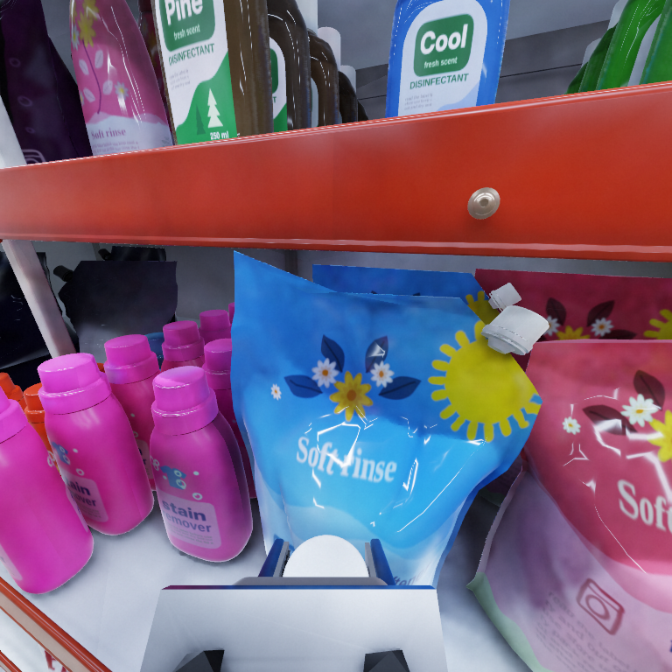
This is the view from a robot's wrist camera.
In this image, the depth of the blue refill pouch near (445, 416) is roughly 0.155 m.
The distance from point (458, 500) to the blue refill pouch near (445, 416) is 0.043 m.
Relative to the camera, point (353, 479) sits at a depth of 0.157 m.
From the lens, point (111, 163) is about 0.163 m away.
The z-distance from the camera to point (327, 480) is 0.157 m.
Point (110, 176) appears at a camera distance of 0.166 m.
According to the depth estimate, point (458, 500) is 0.146 m from the camera.
